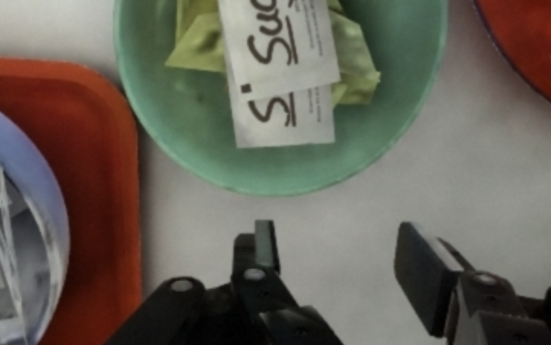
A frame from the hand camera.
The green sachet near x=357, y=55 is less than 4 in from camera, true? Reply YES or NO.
NO

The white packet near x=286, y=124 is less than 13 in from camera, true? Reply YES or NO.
YES

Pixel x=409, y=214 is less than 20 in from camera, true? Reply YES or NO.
YES

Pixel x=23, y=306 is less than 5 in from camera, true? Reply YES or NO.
NO

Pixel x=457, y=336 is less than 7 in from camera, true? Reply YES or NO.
YES

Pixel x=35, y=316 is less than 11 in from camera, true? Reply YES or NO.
YES

